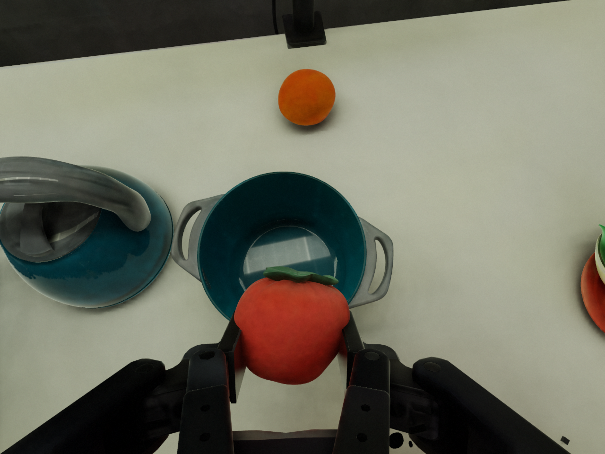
Q: Please say distance from gripper finger tip until the teal pot at (314,237). (in meters) Roughly is fine. Answer in a sentence.
A: I estimate 0.15 m.
Q: left or right for the teal kettle at (99,272)
Tell me briefly.
A: The teal kettle at (99,272)? left.
Q: Distance, please: fingertips to the orange toy fruit at (303,100). (in meters) Roughly is fine. Tell me briefly.
A: 0.22 m.
Q: would 0.07 m of forward travel leave the gripper short of the teal kettle at (99,272)
(Y/N)
A: Y
